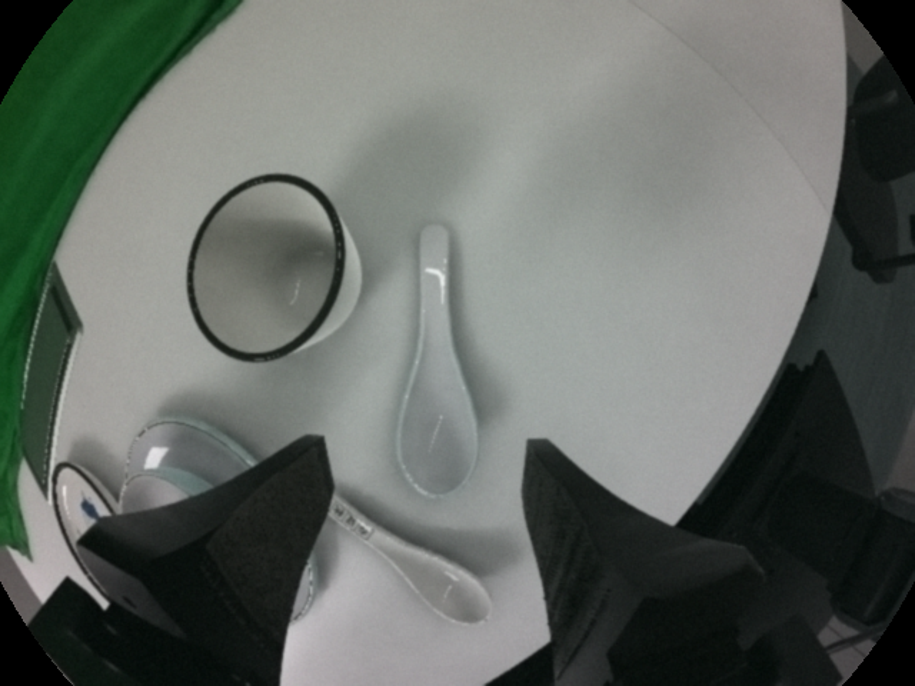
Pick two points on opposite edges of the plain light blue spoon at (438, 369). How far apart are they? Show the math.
True span ≈ 14.4 cm
Opposite edges: (438, 224), (438, 496)
Span in the image = 496 − 224 = 272 px
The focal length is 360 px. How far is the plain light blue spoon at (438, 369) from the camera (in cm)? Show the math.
Depth = focal length × true span / span in the image = 360 × 14.4 / 272 = 19.1 cm
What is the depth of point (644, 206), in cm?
19.2
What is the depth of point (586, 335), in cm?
19.5
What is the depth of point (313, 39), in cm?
18.8
